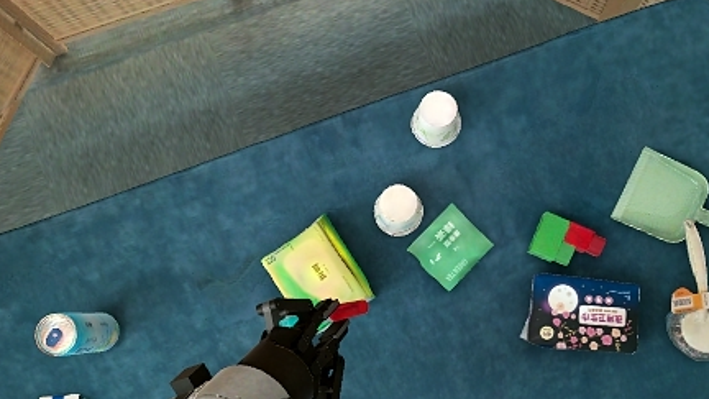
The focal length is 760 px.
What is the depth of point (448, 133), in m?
1.107
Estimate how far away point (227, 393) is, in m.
0.625
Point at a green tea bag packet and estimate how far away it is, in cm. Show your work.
Pixel: (439, 255)
Edge pixels: (426, 271), (472, 224)
Span in pixels = sqrt((472 - 426)^2 + (271 - 224)^2) = 66 px
Real span ≈ 9.8 cm
Distance from the camera = focal length * real span / span in pixels = 760 * 9.8 / 66 = 112.8 cm
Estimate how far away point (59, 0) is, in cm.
170.9
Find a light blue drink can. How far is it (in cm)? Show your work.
Pixel: (89, 335)
Edge pixels: (77, 314), (77, 354)
Span in pixels = 354 - 314 = 40 px
Real span ≈ 5.2 cm
Distance from the camera = focal length * real span / span in pixels = 760 * 5.2 / 40 = 98.8 cm
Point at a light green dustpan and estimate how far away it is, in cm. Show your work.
Pixel: (642, 199)
Edge pixels: (670, 242), (702, 175)
Span in pixels = sqrt((702 - 670)^2 + (242 - 175)^2) = 74 px
Real span ≈ 11.1 cm
Distance from the camera = focal length * real span / span in pixels = 760 * 11.1 / 74 = 114.0 cm
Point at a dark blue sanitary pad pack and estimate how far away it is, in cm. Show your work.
Pixel: (578, 324)
Edge pixels: (528, 309), (638, 317)
Span in pixels = sqrt((638 - 528)^2 + (317 - 309)^2) = 110 px
Real span ≈ 15.3 cm
Distance from the camera = focal length * real span / span in pixels = 760 * 15.3 / 110 = 105.7 cm
